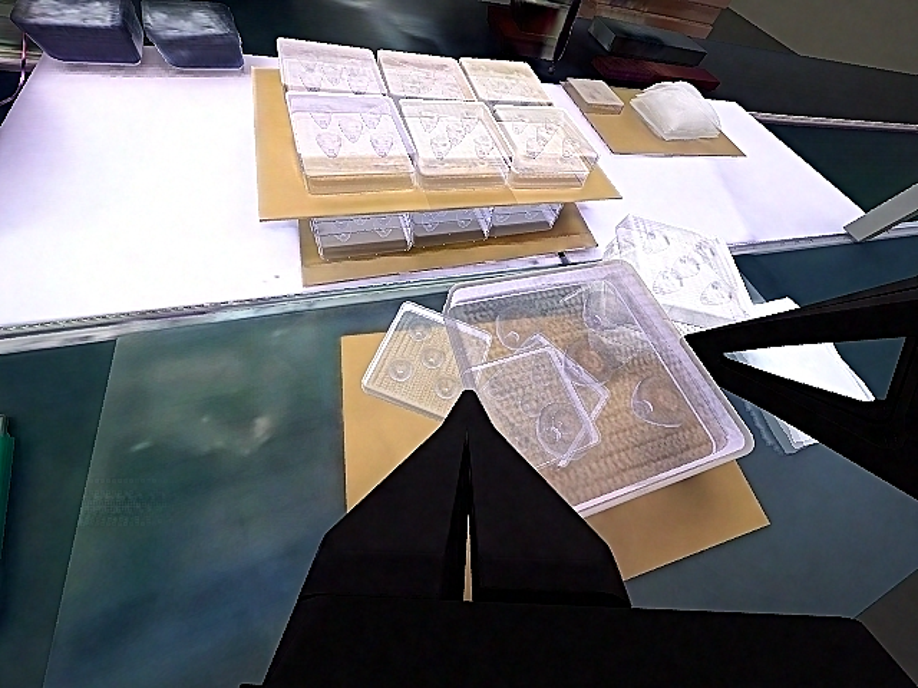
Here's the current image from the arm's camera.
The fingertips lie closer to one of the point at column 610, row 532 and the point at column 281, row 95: the point at column 610, row 532.
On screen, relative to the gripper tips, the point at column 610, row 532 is lower.
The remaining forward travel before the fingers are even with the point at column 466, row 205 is 236 millimetres.
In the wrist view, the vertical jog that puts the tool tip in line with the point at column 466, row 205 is 55 millimetres up.
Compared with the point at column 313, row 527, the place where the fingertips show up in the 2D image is higher.
